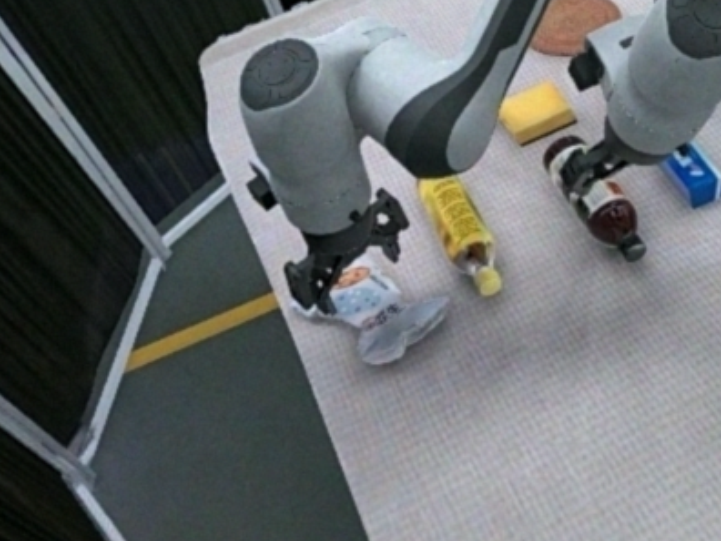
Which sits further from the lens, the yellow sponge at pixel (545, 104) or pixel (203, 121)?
Pixel (203, 121)

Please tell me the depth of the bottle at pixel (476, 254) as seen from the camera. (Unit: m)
0.991 metres

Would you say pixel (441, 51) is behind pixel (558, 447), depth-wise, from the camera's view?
Yes

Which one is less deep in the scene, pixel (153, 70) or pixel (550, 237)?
Pixel (550, 237)

